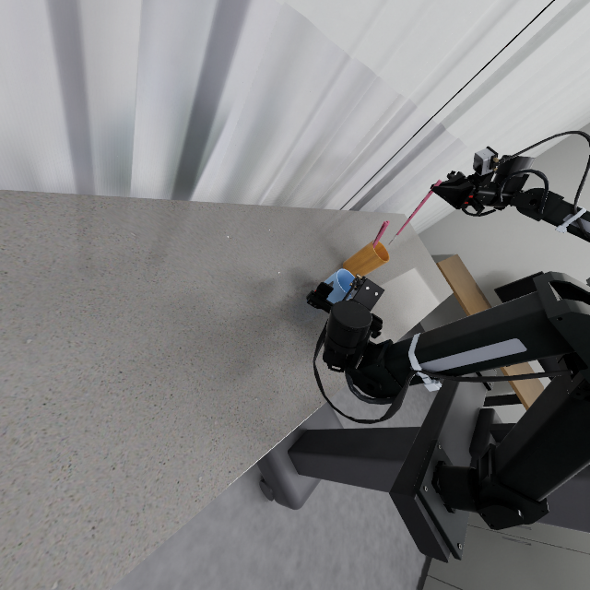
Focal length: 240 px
how much farther the surface at <229, 499> is than the surface at <52, 249>	73.7 cm
the surface at <201, 407> camera distance	39.3 cm
viewer distance to the surface at <308, 114>	53.2 cm
lens-to-surface at <324, 144> distance	65.6 cm
measured depth of the surface at <85, 568>	26.3 cm
the surface at <440, 140> camera range	92.1 cm
real distance the surface at <85, 568> to the surface at <324, 144>	87.3 cm
dist the surface at <229, 499> to the surface at <308, 114>	150.0 cm
